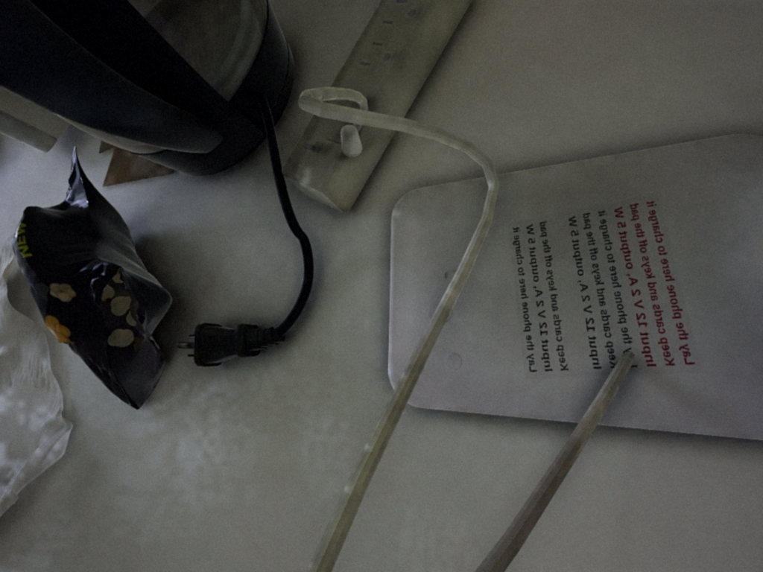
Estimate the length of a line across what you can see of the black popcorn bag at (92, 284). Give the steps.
True size ≈ 14.0 cm
Opposite edges: (45, 207), (155, 386)
Size in pixels = √((155 − 45)² + (386 − 207)²) = 210 px
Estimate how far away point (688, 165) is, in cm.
12.3
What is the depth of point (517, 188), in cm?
14.5
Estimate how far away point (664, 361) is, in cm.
11.1
